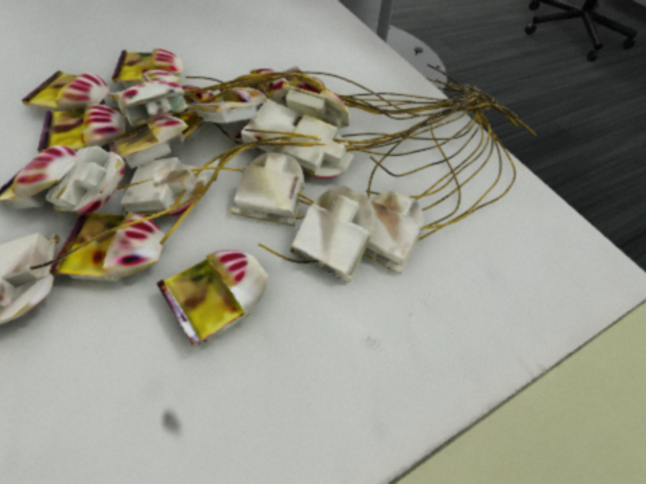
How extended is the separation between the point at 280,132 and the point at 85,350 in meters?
0.14

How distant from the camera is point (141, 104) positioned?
20.2 centimetres

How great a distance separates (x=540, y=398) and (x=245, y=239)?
0.15 m

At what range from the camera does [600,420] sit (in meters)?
0.15

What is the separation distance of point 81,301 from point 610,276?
0.885ft

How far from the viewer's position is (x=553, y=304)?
0.18m

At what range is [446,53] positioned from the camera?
1827 mm

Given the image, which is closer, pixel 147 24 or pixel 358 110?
pixel 358 110

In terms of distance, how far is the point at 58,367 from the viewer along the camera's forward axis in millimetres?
150

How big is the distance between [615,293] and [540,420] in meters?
0.09

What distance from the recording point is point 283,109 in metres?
0.23

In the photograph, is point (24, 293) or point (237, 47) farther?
point (237, 47)

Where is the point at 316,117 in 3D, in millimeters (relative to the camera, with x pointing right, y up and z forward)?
(-3, 78, 225)

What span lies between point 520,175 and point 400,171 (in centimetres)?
8.3

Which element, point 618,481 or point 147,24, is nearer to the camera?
point 618,481

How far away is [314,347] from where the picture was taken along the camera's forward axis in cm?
16.1

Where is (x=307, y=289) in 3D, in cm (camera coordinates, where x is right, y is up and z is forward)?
(-0.7, -2.3, 17.7)

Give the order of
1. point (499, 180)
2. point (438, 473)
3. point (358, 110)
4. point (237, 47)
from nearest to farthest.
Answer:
point (438, 473)
point (499, 180)
point (358, 110)
point (237, 47)

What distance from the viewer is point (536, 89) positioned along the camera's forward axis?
1.70 m

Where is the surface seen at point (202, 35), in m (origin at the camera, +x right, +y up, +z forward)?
(-0.099, 0.171, 0.304)

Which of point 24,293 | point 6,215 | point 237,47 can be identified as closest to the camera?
point 24,293

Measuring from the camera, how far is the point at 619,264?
0.656 ft

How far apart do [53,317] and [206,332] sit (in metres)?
0.07
